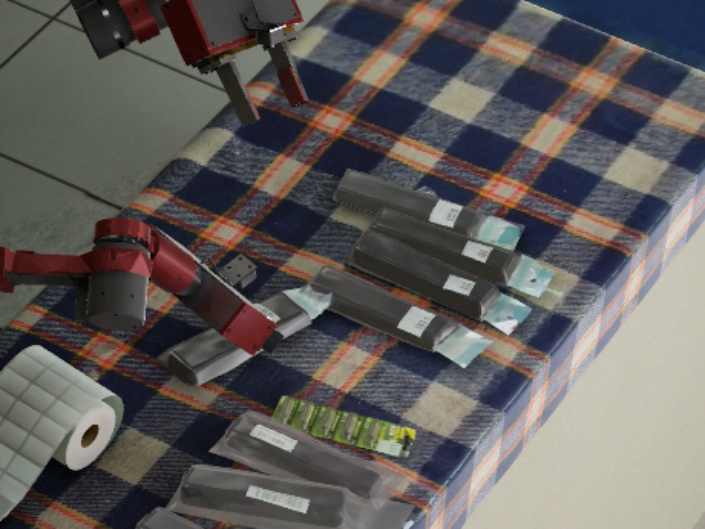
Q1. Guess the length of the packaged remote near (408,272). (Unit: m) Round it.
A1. 0.2

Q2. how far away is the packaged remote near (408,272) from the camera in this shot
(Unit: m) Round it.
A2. 4.3

